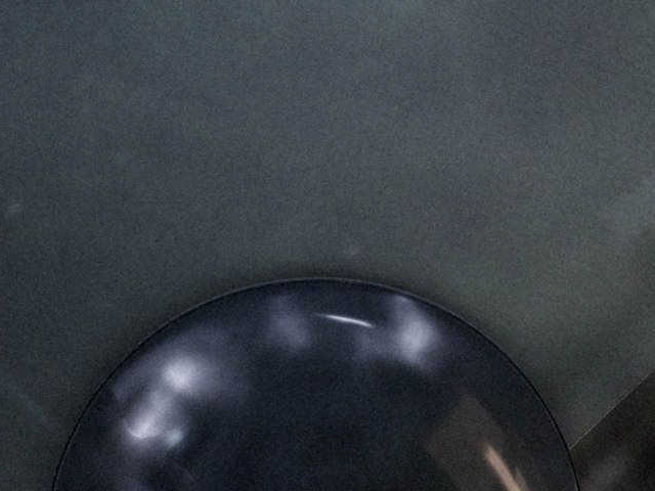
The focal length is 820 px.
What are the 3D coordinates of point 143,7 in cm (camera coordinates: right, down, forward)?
(-3.9, -5.1, 17.7)

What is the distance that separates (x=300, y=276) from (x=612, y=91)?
0.260 ft

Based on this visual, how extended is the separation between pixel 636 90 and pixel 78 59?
0.121m

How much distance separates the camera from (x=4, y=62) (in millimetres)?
178

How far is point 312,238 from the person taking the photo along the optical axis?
0.180 m

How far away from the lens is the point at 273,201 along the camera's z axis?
0.589ft

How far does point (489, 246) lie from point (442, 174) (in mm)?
19

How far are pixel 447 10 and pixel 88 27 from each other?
0.077m

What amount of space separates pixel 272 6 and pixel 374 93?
2.8cm

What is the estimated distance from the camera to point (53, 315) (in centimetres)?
18.2

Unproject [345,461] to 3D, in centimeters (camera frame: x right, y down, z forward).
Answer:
(0.4, 4.4, 16.7)

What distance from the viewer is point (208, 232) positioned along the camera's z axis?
18.0 centimetres

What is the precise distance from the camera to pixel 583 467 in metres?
0.184

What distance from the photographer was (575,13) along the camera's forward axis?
0.176 m

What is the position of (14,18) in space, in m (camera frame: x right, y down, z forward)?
(-0.067, -0.048, 0.177)

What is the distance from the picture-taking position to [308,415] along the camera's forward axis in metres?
0.167

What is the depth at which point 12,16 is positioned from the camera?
0.581ft

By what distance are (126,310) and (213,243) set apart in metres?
0.024
